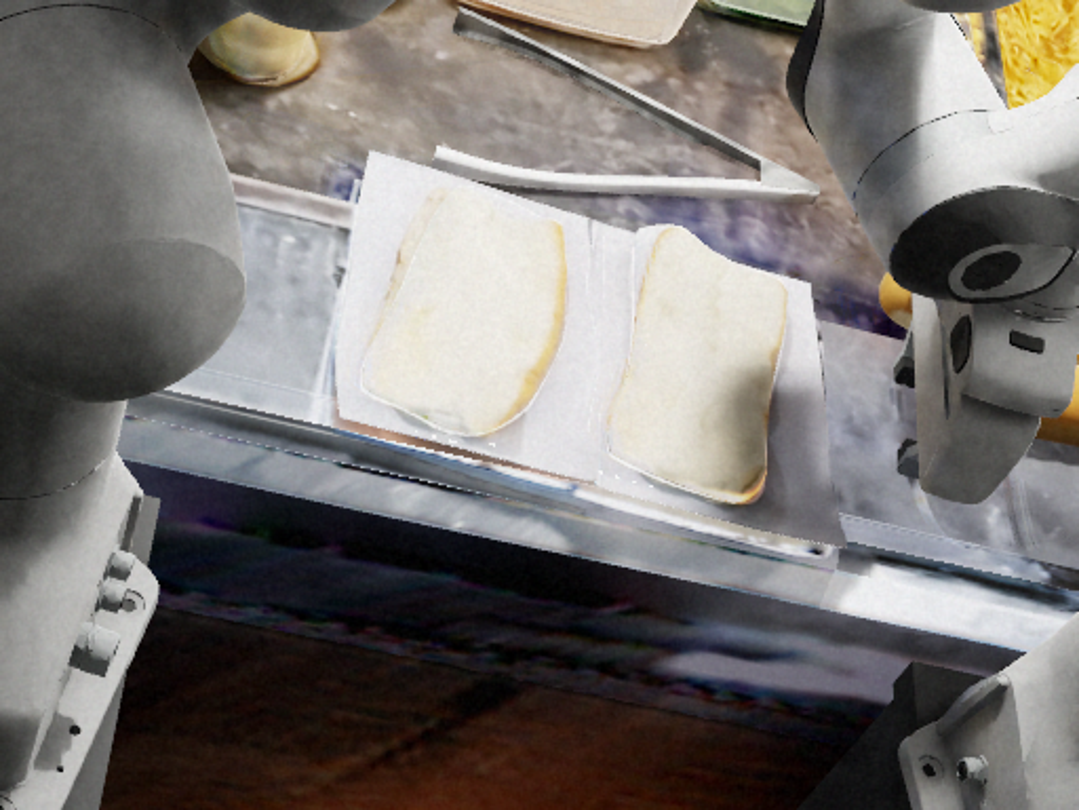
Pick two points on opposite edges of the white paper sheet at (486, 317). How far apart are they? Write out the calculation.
Physical span ≈ 16.0 cm
Opposite edges: (346, 282), (598, 345)
Span in pixels = √((598 - 346)² + (345 - 282)²) = 260 px
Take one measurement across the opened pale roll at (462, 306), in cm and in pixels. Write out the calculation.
Physical span ≈ 10.3 cm
Opposite edges: (404, 279), (558, 352)
Span in pixels = √((558 - 404)² + (352 - 279)²) = 170 px
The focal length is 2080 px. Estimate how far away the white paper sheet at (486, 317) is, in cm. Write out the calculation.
Distance = focal length × physical span / span in pixels = 2080 × 16.0 / 260 = 128.0 cm
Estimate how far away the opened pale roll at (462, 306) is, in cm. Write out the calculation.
Distance = focal length × physical span / span in pixels = 2080 × 10.3 / 170 = 126.0 cm
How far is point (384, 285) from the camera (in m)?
1.252
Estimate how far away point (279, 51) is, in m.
1.341
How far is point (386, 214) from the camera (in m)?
1.288
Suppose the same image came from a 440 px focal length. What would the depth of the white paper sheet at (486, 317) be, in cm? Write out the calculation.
Distance = focal length × physical span / span in pixels = 440 × 16.0 / 260 = 27.1 cm
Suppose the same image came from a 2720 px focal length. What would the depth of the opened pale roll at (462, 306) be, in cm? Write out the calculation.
Distance = focal length × physical span / span in pixels = 2720 × 10.3 / 170 = 164.8 cm
